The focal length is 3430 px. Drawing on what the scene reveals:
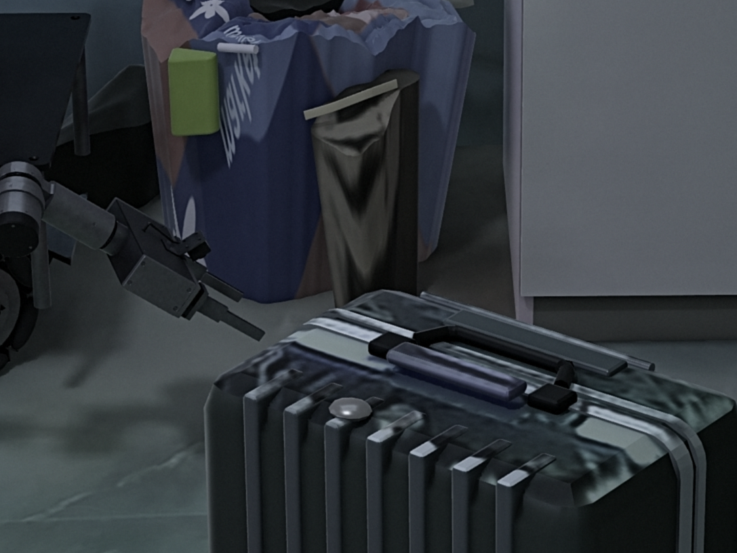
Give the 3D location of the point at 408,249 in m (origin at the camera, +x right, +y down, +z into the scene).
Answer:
(0.050, -0.033, 4.255)

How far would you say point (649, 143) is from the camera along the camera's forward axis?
4.044 m

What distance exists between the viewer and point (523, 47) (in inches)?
157.67

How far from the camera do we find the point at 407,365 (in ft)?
9.096

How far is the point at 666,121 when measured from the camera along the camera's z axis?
403.3cm

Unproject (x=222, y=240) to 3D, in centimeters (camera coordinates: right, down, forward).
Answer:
(-18.2, -4.4, 428.8)

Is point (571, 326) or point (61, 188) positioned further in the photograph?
point (571, 326)

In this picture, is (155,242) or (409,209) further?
(409,209)

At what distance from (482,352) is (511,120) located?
5.041 feet

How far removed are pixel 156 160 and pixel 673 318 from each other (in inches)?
27.56

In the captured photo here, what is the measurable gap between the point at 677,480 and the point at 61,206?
1.203 m

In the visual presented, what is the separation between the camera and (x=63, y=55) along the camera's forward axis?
418.8 cm

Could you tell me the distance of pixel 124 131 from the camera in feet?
14.658

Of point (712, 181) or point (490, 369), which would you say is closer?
point (490, 369)

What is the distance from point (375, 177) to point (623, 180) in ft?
1.009

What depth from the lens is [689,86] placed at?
4.014 m

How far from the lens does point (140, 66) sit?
180.07 inches
